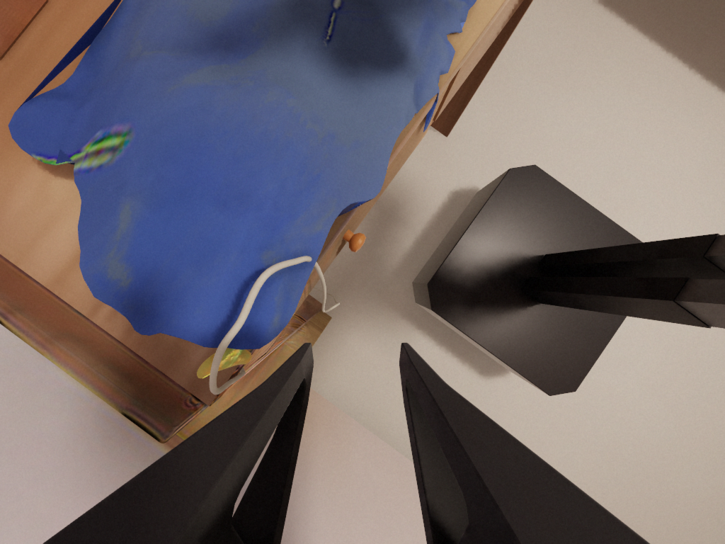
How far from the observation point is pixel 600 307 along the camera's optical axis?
20.71 inches

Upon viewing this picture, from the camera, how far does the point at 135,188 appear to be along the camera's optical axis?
172 millimetres

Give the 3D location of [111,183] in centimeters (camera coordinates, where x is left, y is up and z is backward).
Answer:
(20.2, 7.1, -17.4)

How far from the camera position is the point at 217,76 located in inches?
6.78

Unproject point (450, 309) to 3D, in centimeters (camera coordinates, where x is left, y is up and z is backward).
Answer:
(-29.1, -12.5, -71.7)

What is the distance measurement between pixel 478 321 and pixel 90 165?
84.9 centimetres

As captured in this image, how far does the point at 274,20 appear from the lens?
0.610ft

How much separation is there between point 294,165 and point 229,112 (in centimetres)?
6.0

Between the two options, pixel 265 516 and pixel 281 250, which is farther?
pixel 281 250

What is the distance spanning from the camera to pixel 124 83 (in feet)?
0.583

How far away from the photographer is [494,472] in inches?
1.58

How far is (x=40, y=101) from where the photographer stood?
195 mm

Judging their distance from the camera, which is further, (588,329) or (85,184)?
(588,329)

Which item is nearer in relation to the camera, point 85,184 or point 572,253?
point 85,184

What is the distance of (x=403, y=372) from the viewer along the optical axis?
0.095 meters

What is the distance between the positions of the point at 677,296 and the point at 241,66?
2.302 ft

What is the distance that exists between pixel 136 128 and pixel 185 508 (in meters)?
0.247
